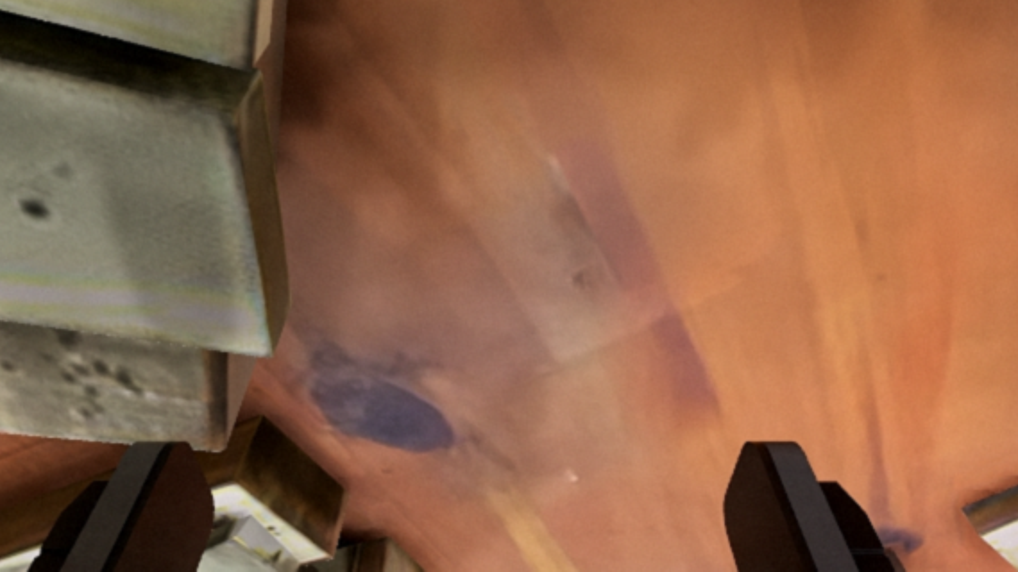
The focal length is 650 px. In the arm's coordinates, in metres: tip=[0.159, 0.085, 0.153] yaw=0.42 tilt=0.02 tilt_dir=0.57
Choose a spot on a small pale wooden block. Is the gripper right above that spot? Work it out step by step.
Small pale wooden block: pixel (1006, 517)
Going straight down, the gripper lands at: (472, 226)
Error right in the picture ~ 0.184 m
Error up in the picture ~ -0.120 m
Picture right, in the arm's axes = (cos(yaw), sin(yaw)) = (cos(0.42), sin(0.42)) = (0.913, 0.408)
Picture up, in the arm's axes = (-sin(yaw), cos(yaw)) = (-0.408, 0.913)
Move = error right * picture right + error up * picture up = 0.184 * (0.913, 0.408) + (-0.120) * (-0.408, 0.913) = (0.217, -0.034) m
Goal = tip + move = (0.159, 0.085) + (0.217, -0.034) = (0.376, 0.051) m
Length of the move = sqrt(0.217**2 + (-0.034)**2) = 0.220 m
Lined up (within 0.02 m)? 0.220 >= 0.02, so no
